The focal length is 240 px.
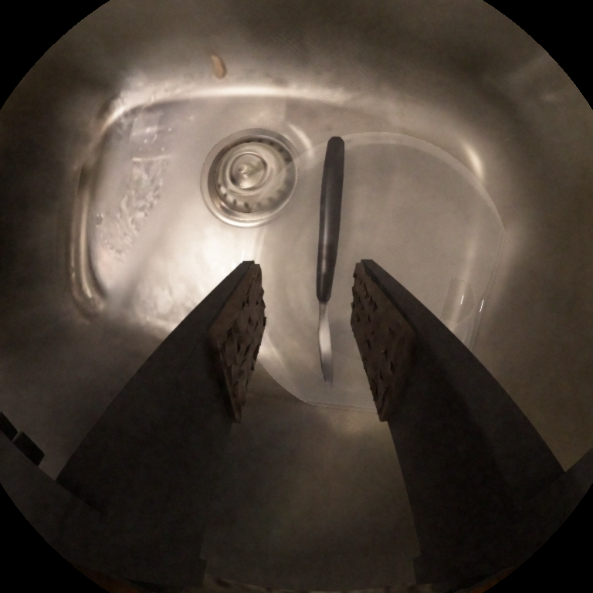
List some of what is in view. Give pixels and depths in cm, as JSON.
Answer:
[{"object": "sink drain strainer", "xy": [214, 152], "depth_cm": 16.7}, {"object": "black handled knife", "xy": [330, 185], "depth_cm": 13.7}]

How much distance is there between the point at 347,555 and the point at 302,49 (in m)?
0.308

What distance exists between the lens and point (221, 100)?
0.154 metres

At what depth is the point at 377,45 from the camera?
9.0cm

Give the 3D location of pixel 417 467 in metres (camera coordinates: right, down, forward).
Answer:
(0.021, 0.029, 0.030)

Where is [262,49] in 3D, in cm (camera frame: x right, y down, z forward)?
(-2.5, -18.3, 11.0)

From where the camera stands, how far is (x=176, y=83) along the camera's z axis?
0.462 ft

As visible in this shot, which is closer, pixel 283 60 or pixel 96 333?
pixel 283 60

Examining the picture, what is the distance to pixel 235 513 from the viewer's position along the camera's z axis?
8.5 centimetres

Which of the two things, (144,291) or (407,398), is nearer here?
(407,398)

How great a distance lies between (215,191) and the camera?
0.172m

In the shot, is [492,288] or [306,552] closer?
[306,552]

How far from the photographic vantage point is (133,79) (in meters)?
0.125

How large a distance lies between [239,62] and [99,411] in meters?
0.285

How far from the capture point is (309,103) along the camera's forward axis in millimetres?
152

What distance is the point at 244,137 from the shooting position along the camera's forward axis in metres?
0.160

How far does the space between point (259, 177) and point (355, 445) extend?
20.0 centimetres

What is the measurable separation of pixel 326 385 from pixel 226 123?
0.230 m
